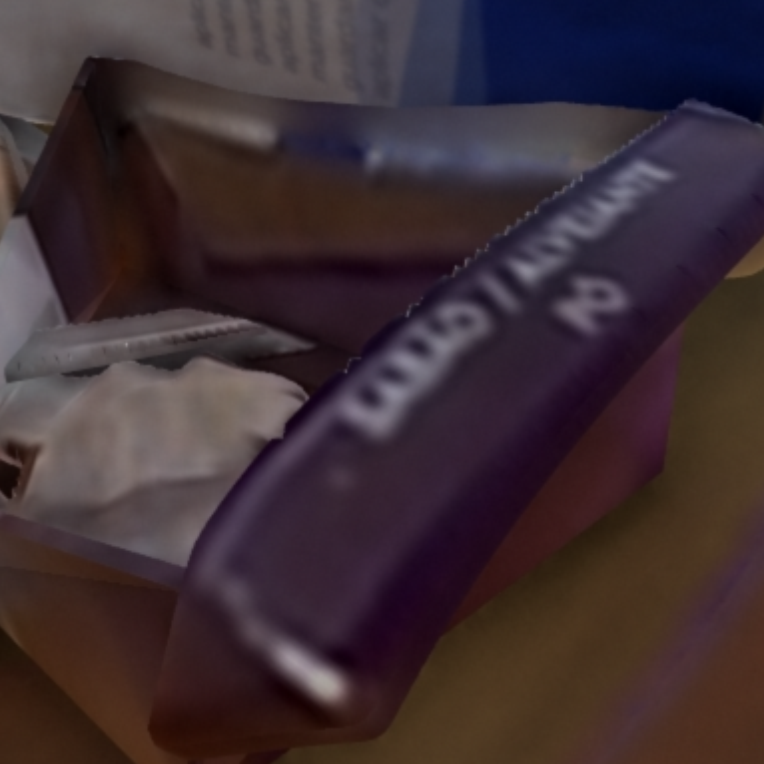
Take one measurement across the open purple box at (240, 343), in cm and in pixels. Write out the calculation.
Physical size ≈ 9.2 cm
Endpoints: (8, 221), (588, 527)
Size in pixels = √((588 − 8)² + (527 − 221)²) = 656 px
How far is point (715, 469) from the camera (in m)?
0.122
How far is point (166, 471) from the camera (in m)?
0.104
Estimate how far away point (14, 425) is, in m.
0.114
